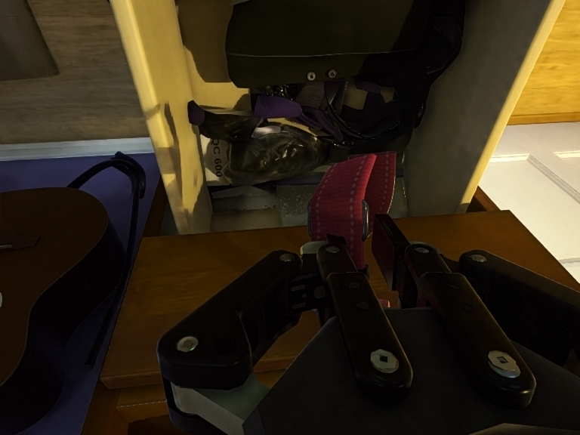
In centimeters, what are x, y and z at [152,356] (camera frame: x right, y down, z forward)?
(-8.8, 8.9, 21.1)

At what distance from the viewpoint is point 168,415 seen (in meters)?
0.222

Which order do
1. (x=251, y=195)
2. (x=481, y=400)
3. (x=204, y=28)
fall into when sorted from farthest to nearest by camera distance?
(x=251, y=195) > (x=204, y=28) > (x=481, y=400)

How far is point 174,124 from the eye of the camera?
28.8 cm

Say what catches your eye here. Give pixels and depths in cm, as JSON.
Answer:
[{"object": "purple leash", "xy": [276, 99], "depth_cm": 37.4}, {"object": "acoustic guitar", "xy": [53, 229], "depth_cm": 65.5}]

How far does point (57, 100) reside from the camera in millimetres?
1121

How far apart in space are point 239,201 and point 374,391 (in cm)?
39.9

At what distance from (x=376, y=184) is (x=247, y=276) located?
90 millimetres

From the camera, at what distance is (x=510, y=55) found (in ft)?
0.862

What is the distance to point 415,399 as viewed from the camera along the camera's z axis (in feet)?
0.227

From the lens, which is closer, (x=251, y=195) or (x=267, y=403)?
(x=267, y=403)

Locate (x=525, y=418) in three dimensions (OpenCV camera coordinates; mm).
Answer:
(47, 40, 65)

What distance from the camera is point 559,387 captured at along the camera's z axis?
0.238ft

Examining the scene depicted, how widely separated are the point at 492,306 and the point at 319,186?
0.269ft

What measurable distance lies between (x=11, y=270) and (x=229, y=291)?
2.222 ft

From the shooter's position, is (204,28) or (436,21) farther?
(204,28)

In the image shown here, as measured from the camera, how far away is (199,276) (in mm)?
260

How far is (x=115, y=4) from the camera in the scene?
7.82 inches
